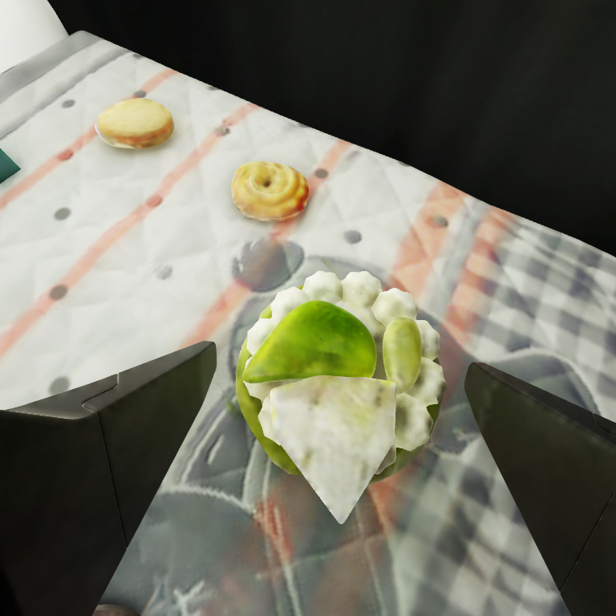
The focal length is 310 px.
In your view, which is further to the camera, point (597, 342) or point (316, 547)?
point (597, 342)

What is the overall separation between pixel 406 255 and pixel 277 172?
0.080 metres

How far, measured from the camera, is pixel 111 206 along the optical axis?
0.555ft

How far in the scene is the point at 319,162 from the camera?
0.184 meters

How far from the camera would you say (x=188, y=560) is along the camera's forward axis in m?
0.106

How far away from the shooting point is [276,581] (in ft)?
0.339

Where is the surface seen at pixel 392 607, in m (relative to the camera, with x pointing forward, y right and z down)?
(0.101, 0.027, 0.096)

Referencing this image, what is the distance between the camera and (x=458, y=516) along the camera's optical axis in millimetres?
111

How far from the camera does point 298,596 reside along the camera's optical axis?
102 millimetres

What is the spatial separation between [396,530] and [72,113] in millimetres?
284

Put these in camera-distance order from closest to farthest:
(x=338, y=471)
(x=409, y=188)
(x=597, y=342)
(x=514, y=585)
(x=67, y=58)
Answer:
1. (x=338, y=471)
2. (x=514, y=585)
3. (x=597, y=342)
4. (x=409, y=188)
5. (x=67, y=58)

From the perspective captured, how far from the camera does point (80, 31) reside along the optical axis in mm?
239

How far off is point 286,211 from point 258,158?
48 millimetres

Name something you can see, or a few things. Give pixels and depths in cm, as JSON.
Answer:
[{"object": "golden swirl cookie", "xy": [257, 198], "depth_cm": 16.2}, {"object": "light brown oval cookie", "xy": [122, 125], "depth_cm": 18.1}, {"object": "green cake", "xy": [340, 353], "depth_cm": 8.0}]

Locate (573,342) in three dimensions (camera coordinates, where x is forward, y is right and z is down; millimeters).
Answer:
(139, 117, 15)

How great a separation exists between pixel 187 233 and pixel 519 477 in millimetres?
164

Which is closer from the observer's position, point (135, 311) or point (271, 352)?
point (271, 352)

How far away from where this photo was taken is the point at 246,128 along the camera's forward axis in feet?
0.641
